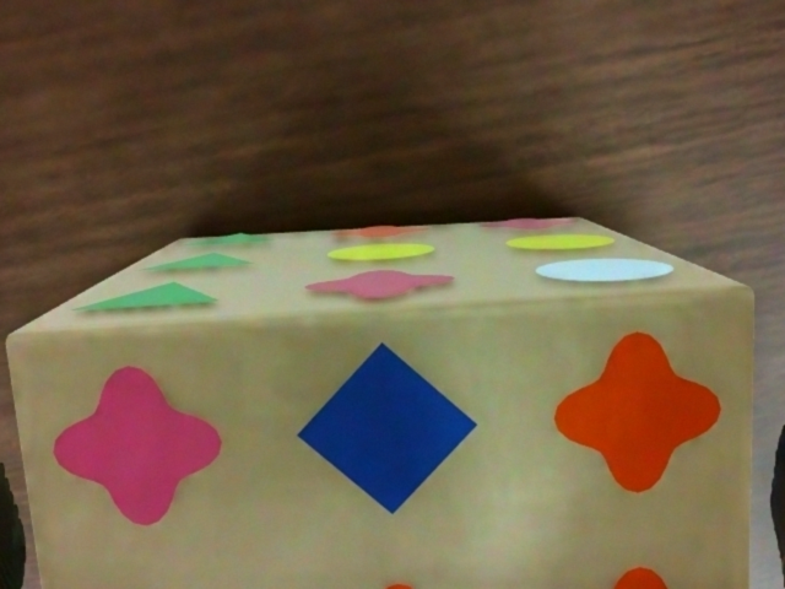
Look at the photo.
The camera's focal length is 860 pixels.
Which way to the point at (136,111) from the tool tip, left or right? left
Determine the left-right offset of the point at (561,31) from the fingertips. right by 2.3 cm
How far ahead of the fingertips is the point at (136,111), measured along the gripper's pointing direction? around 4.0 cm
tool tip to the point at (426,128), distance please around 4.6 cm
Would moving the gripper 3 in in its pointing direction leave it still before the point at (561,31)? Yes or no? no
